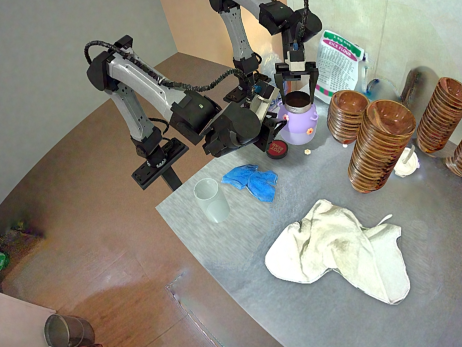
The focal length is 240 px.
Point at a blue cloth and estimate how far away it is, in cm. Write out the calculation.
Position in the image: (249, 175)
Edges: (227, 172), (275, 188)
Apparent size = sqrt((275 - 227)^2 + (188 - 172)^2) = 51 px
True size: about 15.1 cm
Depth = focal length * true size / apparent size = 240 * 15.1 / 51 = 71.1 cm
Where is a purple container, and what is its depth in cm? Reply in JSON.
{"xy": [298, 121], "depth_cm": 56.8}
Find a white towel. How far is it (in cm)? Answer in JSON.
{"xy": [344, 250], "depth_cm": 49.3}
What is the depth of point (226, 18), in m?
0.71
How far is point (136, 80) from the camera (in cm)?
41.6
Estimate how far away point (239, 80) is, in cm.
90.0
